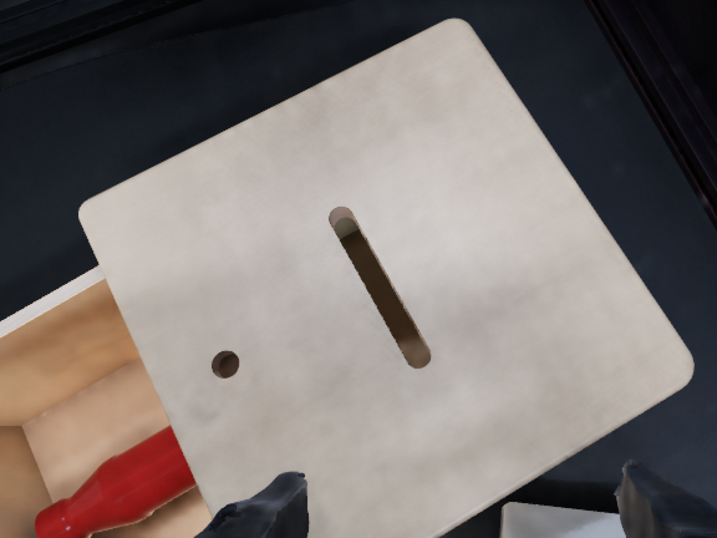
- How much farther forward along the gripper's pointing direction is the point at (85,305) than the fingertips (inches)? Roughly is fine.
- ~4 inches
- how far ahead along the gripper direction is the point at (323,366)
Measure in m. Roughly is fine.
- ~0.07 metres
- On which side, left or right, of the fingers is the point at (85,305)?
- left
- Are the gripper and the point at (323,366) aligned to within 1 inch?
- no
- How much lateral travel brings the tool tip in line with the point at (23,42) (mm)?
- left: 221 millimetres
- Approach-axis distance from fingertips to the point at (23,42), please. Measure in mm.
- ~261 millimetres
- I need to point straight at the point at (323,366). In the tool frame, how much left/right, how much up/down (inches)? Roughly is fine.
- left: 2 inches, down: 1 inch
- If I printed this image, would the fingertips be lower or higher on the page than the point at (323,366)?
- lower
